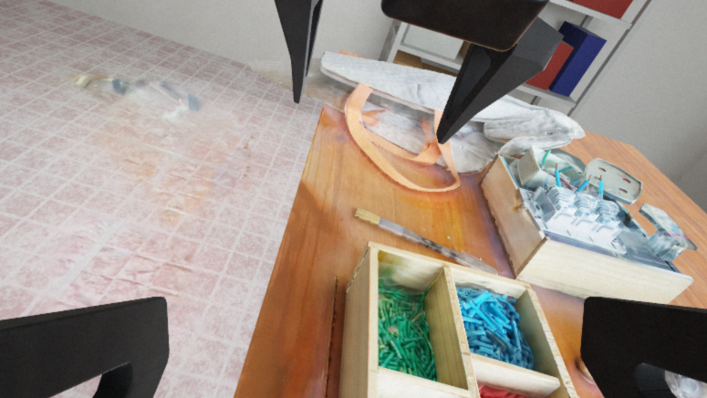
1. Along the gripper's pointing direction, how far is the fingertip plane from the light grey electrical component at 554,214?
30.4 centimeters
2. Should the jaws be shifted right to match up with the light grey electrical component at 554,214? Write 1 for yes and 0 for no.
1
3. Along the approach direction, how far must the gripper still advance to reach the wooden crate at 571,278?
30.1 centimeters
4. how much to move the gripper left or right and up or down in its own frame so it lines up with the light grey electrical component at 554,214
21.0 centimeters right / 5.7 centimeters down
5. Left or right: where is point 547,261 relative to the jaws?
right
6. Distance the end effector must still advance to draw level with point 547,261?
29.3 centimeters
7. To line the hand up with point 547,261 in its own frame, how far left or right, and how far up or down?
20.1 centimeters right / 10.2 centimeters down
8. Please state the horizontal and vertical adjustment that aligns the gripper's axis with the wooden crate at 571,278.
23.1 centimeters right / 12.4 centimeters down
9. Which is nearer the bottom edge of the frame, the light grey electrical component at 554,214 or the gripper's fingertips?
the gripper's fingertips
